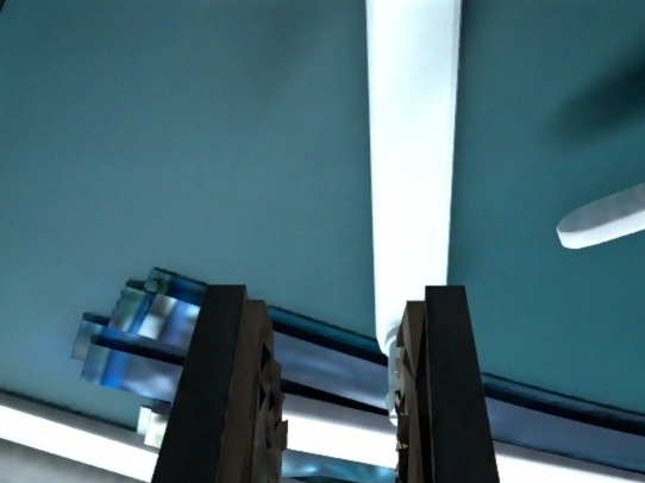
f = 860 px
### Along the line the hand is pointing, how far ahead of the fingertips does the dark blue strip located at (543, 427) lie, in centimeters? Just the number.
5.1

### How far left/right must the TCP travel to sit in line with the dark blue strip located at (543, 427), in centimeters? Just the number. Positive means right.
4.1

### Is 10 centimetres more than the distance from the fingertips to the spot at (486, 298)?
Yes

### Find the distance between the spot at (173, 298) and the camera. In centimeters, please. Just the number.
16.8

